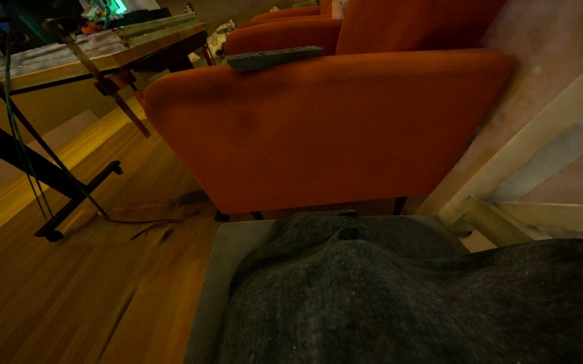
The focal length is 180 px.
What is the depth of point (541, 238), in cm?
18.2
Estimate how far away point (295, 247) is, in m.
0.222
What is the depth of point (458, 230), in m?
0.273
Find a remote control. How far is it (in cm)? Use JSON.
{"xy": [237, 63], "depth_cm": 29.7}
